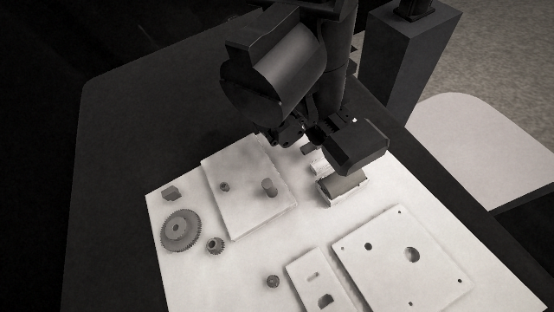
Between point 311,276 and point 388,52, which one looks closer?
point 311,276

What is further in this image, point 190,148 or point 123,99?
point 123,99

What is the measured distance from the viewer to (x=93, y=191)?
16.61 inches

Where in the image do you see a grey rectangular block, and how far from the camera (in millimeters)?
(169, 191), 354 millimeters

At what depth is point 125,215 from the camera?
0.384m

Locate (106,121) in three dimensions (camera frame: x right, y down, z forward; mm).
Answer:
(-390, -78, 515)

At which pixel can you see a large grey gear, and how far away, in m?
(172, 234), 0.324 m

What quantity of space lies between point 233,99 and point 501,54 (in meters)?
2.003

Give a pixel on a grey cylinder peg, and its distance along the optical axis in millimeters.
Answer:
(266, 182), 307 millimeters

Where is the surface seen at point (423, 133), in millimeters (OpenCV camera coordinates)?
(593, -89, 908)

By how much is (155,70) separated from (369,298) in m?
0.658

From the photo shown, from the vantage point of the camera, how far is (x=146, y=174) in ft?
1.377

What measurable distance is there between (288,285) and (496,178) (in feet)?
2.947

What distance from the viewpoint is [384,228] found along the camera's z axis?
290 mm

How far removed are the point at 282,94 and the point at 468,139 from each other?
1.030 m

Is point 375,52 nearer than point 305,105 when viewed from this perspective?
No

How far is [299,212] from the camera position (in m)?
0.328

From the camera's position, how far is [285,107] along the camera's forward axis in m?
0.147

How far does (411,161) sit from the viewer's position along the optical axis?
34.4 centimetres

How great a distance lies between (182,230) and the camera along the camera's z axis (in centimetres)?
32.4
